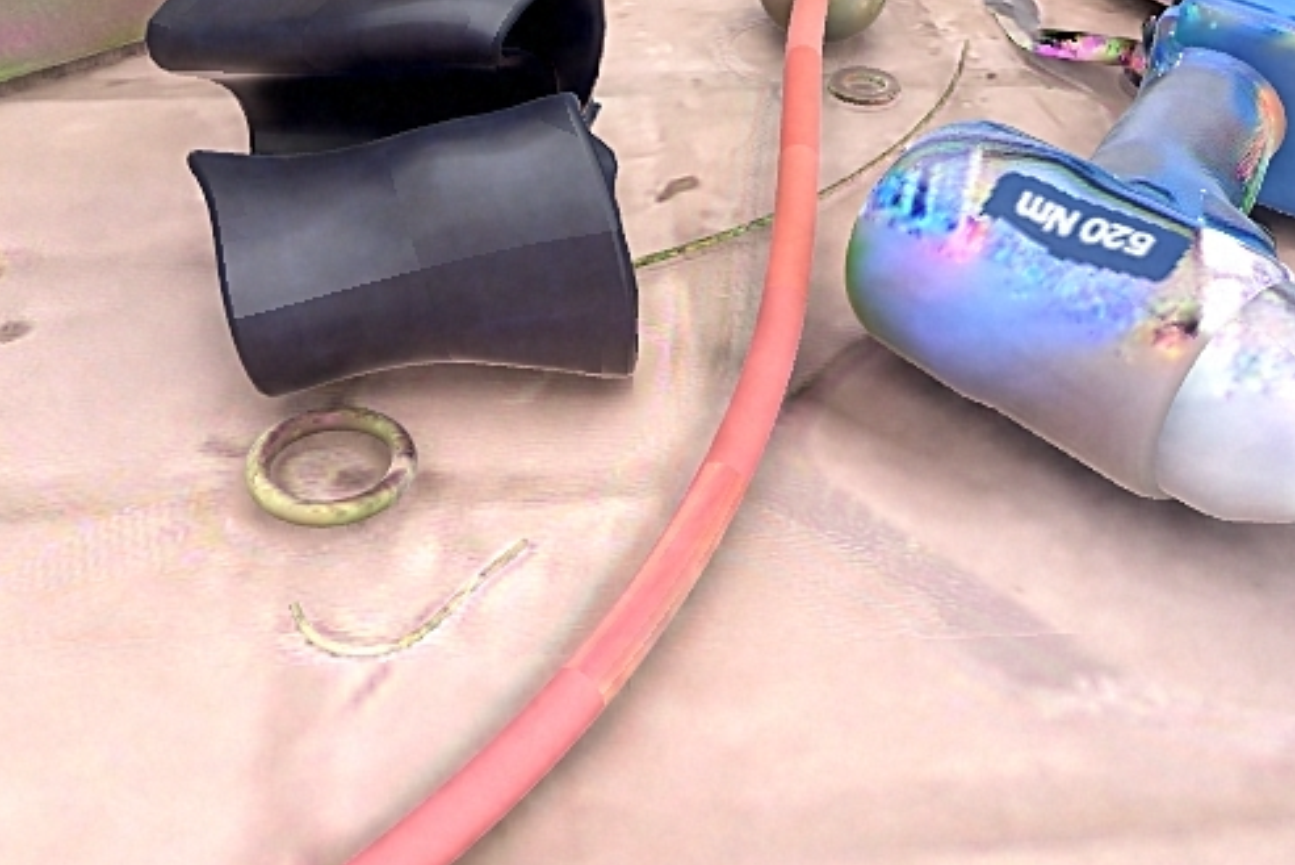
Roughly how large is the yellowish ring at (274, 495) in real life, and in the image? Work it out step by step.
True size ≈ 3.9 cm
Edges: (244, 466), (417, 466)
Size in the image = 417 - 244 = 173 px
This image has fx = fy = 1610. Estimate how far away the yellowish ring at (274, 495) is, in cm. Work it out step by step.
Depth = focal length × true size / size in the image = 1610 × 3.9 / 173 = 36.3 cm
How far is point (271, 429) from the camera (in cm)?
38.2
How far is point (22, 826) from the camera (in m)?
0.295
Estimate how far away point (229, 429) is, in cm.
39.1
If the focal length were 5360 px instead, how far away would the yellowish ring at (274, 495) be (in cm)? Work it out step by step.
Depth = focal length × true size / size in the image = 5360 × 3.9 / 173 = 120.8 cm
